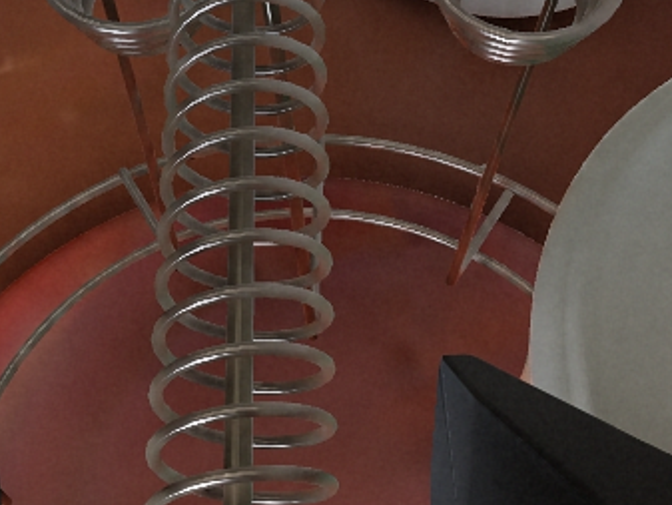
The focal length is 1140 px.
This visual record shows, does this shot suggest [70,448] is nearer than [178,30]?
No

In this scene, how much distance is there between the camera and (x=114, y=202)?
0.288 meters

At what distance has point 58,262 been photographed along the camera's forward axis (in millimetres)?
265

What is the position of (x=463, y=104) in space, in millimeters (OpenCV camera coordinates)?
(34, -39, 305)

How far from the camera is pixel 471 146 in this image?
0.298 metres

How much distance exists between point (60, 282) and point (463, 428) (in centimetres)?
19.9

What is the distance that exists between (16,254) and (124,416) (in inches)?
2.10

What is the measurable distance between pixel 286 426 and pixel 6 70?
0.422 ft

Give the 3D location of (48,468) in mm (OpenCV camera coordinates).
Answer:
(-64, 48, 251)

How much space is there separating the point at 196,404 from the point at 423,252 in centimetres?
6.6

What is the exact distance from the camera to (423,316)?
271mm

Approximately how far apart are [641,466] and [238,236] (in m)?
0.047

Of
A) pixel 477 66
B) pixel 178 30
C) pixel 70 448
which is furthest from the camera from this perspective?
pixel 477 66

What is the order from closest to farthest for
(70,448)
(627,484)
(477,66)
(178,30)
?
1. (627,484)
2. (178,30)
3. (70,448)
4. (477,66)

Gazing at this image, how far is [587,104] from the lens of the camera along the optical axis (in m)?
0.305

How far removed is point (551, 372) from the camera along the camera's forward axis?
12.4 cm

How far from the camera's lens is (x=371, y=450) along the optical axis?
0.255m

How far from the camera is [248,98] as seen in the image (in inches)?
4.17

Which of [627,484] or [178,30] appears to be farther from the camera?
[178,30]

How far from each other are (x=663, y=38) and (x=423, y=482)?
0.474 ft

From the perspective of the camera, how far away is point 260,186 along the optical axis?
0.100 meters

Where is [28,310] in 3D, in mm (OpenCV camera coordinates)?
(-72, 13, 262)
